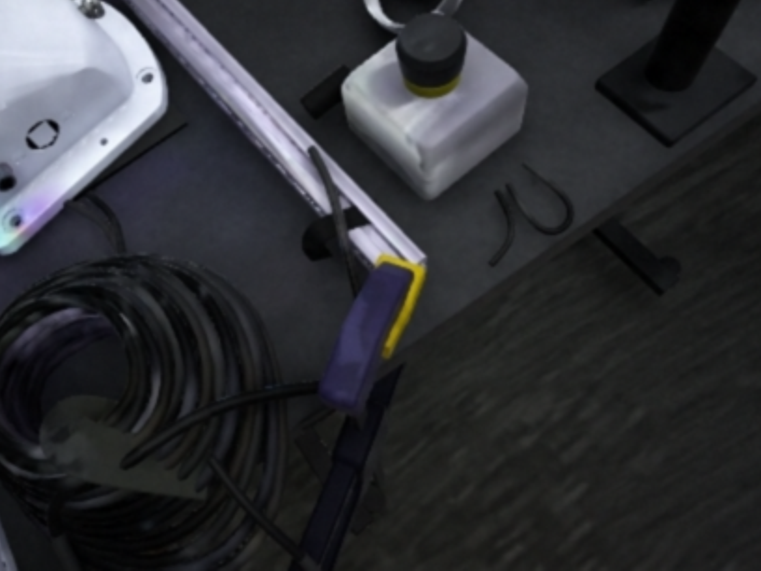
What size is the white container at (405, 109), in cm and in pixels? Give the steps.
Real size ≈ 9.0 cm
Opposite edges: (369, 146), (488, 50)
Apparent size = √((488 - 369)² + (146 - 50)²) = 153 px
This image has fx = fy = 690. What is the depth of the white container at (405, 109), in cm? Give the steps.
Distance from the camera = focal length · real size / apparent size = 690 · 9.0 / 153 = 40.6 cm
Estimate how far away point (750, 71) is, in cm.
40.9
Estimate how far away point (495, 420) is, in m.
1.264
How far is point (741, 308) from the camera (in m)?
1.274
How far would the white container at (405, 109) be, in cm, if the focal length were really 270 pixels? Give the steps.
Distance from the camera = focal length · real size / apparent size = 270 · 9.0 / 153 = 15.9 cm
